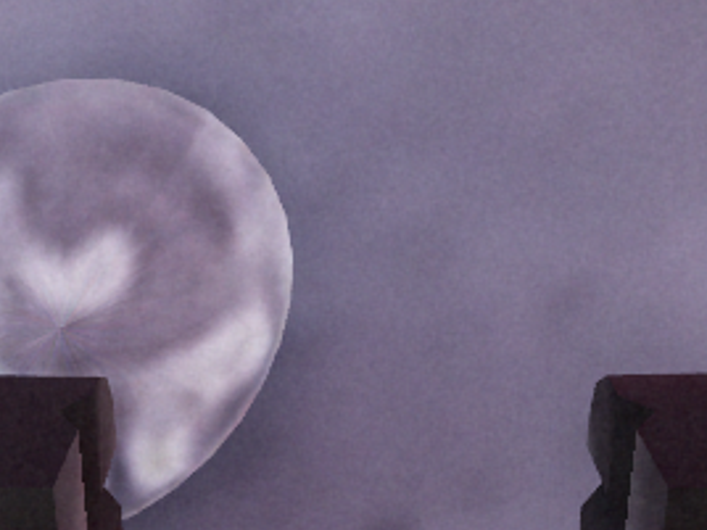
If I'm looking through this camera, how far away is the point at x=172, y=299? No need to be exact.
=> ~9 cm
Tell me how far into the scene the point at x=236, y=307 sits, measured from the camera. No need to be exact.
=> ~9 cm
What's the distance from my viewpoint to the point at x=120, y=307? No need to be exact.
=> ~9 cm
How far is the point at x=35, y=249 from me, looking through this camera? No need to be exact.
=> ~8 cm
